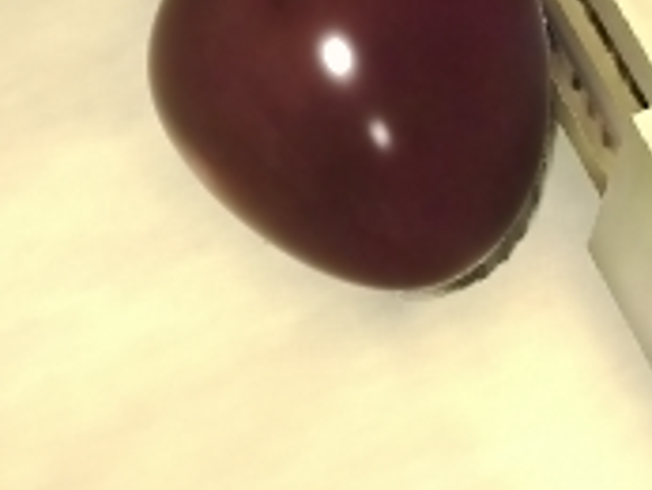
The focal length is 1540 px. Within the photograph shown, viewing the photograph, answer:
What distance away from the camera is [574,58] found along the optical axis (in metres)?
0.206

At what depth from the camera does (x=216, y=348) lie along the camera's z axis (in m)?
0.219

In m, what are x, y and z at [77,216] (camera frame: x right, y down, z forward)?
(-0.035, -0.004, 0.226)

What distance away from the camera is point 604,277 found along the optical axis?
8.59 inches

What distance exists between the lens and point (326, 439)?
0.702ft

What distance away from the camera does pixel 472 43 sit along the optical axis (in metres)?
0.181

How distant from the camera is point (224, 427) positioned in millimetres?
215

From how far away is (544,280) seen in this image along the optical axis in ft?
0.721

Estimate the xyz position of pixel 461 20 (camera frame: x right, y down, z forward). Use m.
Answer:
(0.016, -0.027, 0.181)

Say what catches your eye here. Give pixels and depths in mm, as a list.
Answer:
- dark red round fruit [348,156]: 180 mm

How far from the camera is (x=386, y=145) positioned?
17.9cm
